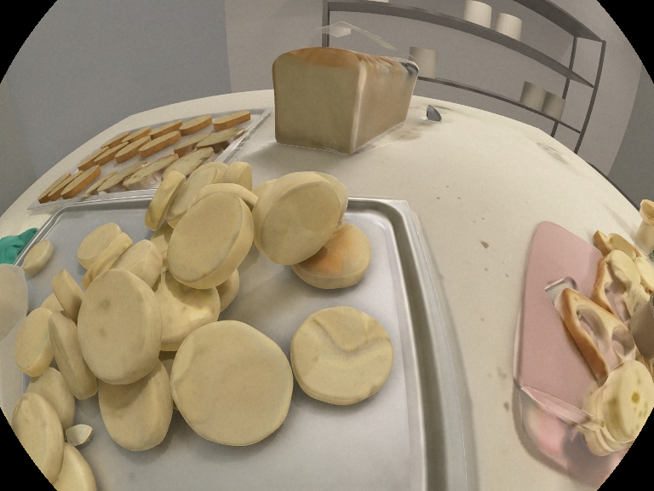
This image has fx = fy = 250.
(1) Report the depth value at the spot at pixel x=56, y=290. In mm, please.
Solution: The spot at pixel x=56, y=290 sits about 75 mm away.
(2) Can you tell if the pink cutting board @ x=546, y=363 is more than 230 mm away from the camera? (Y/N)
Solution: N
(3) Estimate the distance between the camera and the bread loaf @ x=307, y=88. In mm, please.
Solution: The depth is 260 mm.
(4) Pick the farther one: the spot at pixel x=256, y=110 or the spot at pixel x=422, y=340.
Solution: I think the spot at pixel x=256, y=110.
(5) Work out whether the bread round @ x=221, y=244 or the spot at pixel x=201, y=360 is the more distant one.
Solution: It would be the bread round @ x=221, y=244.
(6) How far into the scene is the spot at pixel x=122, y=135, counting from the camera? In mm, please.
Solution: It's about 423 mm away.
(7) Tell me the distance from the viewpoint to the spot at pixel x=257, y=231. In mm, please.
Solution: The spot at pixel x=257, y=231 sits about 119 mm away.
(8) How far does the camera sit from the spot at pixel x=161, y=133? In mm, please.
Solution: 393 mm, roughly.
